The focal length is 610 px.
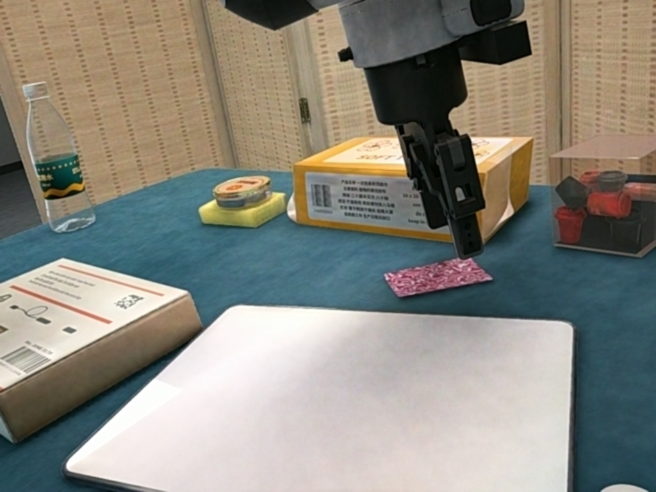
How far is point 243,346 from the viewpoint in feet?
1.567

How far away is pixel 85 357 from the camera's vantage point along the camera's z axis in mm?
436

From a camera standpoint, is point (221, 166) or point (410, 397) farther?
point (221, 166)

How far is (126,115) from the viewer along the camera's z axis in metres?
1.500

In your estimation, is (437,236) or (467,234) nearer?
(467,234)

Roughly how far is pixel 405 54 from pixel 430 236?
243 millimetres

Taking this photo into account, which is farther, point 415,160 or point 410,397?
point 415,160

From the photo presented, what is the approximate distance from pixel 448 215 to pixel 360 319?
108mm

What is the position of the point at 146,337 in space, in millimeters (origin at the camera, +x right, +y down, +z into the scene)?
(-141, 71, 474)

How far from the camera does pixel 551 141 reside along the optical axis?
4.044 ft

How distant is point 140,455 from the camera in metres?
0.371

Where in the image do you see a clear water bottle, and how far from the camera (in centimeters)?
[43,148], 83.2 centimeters

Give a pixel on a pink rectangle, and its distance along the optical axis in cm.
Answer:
(434, 272), 56.1 cm

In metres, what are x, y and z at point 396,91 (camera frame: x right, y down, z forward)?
(0.051, -0.116, 0.460)

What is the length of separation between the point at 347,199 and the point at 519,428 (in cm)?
39.5

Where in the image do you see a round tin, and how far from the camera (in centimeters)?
(251,200), 78.1 centimeters

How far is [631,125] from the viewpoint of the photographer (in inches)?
40.82

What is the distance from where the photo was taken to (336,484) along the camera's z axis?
323 mm

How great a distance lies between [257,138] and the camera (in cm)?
145.5

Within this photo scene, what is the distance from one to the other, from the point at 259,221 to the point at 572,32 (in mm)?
743
